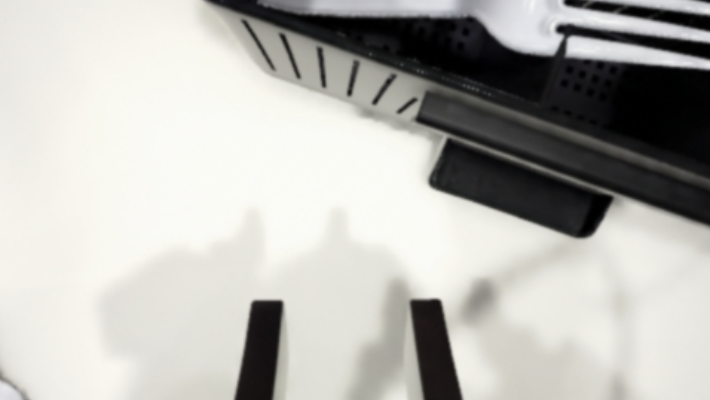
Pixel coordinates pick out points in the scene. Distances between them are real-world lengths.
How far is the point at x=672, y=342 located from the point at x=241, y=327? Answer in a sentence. The actual distance between the point at x=672, y=342 and the point at x=241, y=327 is close to 197mm.
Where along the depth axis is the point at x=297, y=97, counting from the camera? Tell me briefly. The depth of the point at x=297, y=97 is 238mm.
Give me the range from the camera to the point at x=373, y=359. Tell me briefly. The depth of the point at x=373, y=359 is 249mm.
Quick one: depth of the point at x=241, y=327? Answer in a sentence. Along the camera's viewing axis, the point at x=241, y=327 is 246mm out.
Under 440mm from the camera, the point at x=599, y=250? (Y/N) Y.
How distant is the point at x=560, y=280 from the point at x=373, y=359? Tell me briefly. Straight-line distance, the point at x=373, y=359 to the point at x=560, y=280: 92mm.
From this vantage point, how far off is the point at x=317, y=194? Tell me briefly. The point at x=317, y=194 appears at a camera distance of 242mm.
